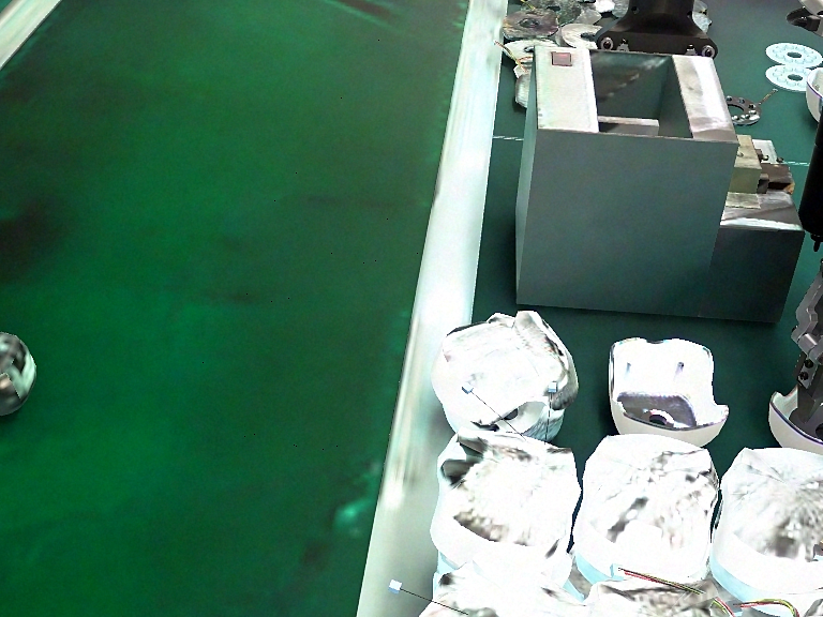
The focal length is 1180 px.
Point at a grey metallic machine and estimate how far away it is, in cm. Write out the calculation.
Position in the image: (655, 153)
Edge pixels: (519, 173), (791, 193)
Size in the image = sqrt((791 - 519)^2 + (193 - 173)^2) = 273 px
Real size: about 19.5 cm
Distance from the camera = focal length * real size / size in the image = 1180 * 19.5 / 273 = 84.3 cm
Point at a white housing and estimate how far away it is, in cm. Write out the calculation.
Position in the image: (675, 366)
Edge pixels: (608, 390), (712, 393)
Size in the image = sqrt((712 - 608)^2 + (393 - 390)^2) = 104 px
Real size: about 6.7 cm
Distance from the camera = focal length * real size / size in the image = 1180 * 6.7 / 104 = 76.0 cm
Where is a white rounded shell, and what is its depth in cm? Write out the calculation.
Position in the image: (783, 508)
Edge pixels: (767, 449), (767, 591)
Size in the image = 591 - 449 = 142 px
Real size: about 7.1 cm
Distance from the camera = focal length * real size / size in the image = 1180 * 7.1 / 142 = 59.0 cm
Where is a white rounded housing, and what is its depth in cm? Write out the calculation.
Position in the image: (663, 533)
Edge pixels: (583, 498), (711, 516)
Size in the image = sqrt((711 - 583)^2 + (516 - 498)^2) = 129 px
Real size: about 6.2 cm
Distance from the camera = focal length * real size / size in the image = 1180 * 6.2 / 129 = 56.7 cm
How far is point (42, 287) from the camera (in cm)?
85.5
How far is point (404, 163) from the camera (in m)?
1.018
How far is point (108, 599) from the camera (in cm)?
63.5
